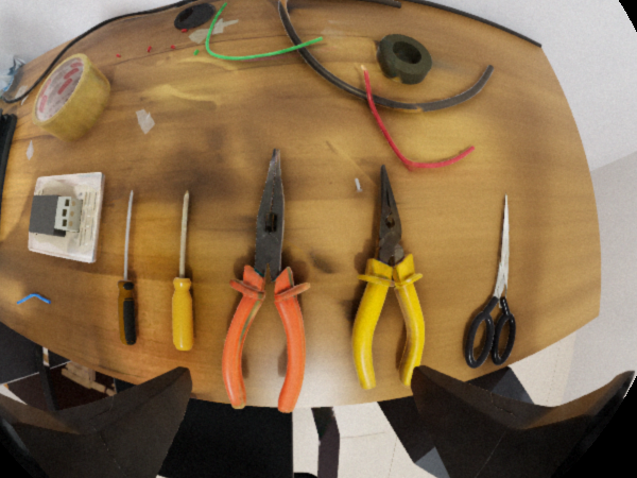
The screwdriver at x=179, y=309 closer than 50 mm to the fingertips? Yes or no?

No

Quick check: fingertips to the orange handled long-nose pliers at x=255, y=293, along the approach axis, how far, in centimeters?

8.5 cm

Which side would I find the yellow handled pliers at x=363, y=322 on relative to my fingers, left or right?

Right

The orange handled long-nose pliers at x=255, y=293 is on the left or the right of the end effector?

Left

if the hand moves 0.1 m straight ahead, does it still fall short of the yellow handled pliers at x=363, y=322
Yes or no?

No

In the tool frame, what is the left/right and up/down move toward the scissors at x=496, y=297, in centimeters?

Right: 17.8 cm; down: 1.6 cm

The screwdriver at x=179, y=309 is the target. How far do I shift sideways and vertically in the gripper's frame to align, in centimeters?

Left: 8.9 cm; down: 1.0 cm

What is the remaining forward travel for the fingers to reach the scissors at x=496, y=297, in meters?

0.097 m

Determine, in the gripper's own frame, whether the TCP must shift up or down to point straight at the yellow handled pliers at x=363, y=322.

Down

